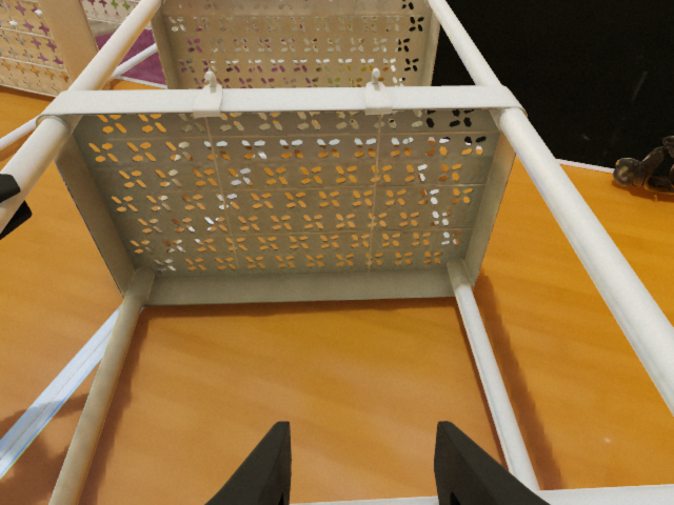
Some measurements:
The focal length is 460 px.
Gripper-frame vertical error to the white plastic clip near (379, 96)?
a. down 2.7 inches b. up 2.7 inches
b.
Gripper-frame vertical error to pixel (368, 504)?
a. down 1.3 inches b. up 1.3 inches
a.
Question for the scene: gripper goes 15 inches ahead in its facing direction — is the white plastic clip near (379, 96) still beyond it?
a. Yes b. No
b.
Is the white plastic clip near (379, 96) to the gripper's left or to its right?
a. right b. left
a.
How far in the gripper's pointing direction does pixel (410, 257) lie beyond the fingertips?
a. 21.8 inches b. 12.6 inches c. 37.5 inches
b.
Checking: how far is pixel (121, 276) from my camera right now?
a. 8.1 inches b. 15.9 inches
b.
